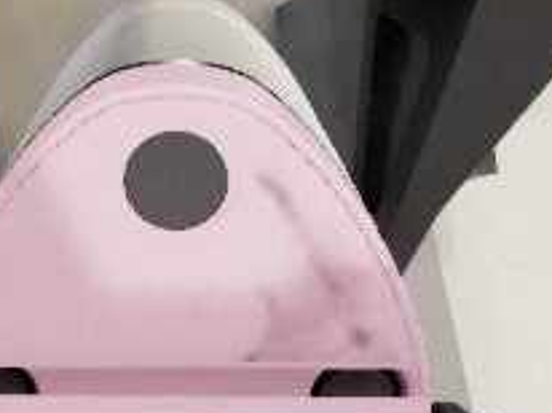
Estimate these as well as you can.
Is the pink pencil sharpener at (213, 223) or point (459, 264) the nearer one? The pink pencil sharpener at (213, 223)
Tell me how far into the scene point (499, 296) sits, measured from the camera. About 50.1 cm
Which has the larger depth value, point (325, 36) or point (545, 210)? Point (545, 210)
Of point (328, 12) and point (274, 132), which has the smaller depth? Point (274, 132)
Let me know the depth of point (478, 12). About 11.6 cm
